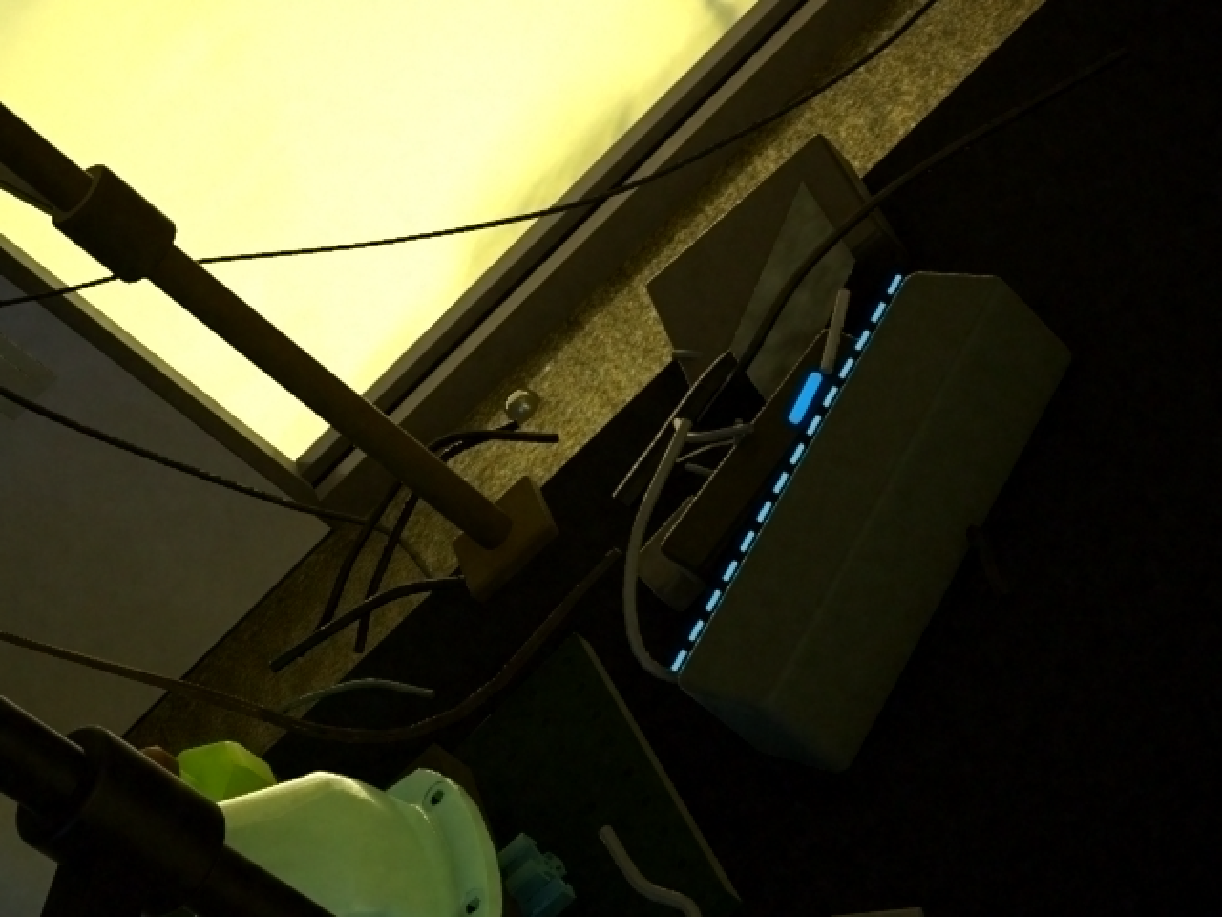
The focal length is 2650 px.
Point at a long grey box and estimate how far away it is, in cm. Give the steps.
Location: (875, 451)
Edges: (750, 744), (1010, 288)
Apparent size = √((1010 − 750)² + (744 − 288)²) = 525 px
True size ≈ 23.9 cm
Depth = focal length × true size ÷ apparent size = 2650 × 23.9 ÷ 525 = 120.6 cm
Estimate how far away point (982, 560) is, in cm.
119.2
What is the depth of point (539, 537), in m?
1.443
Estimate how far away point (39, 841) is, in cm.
76.2
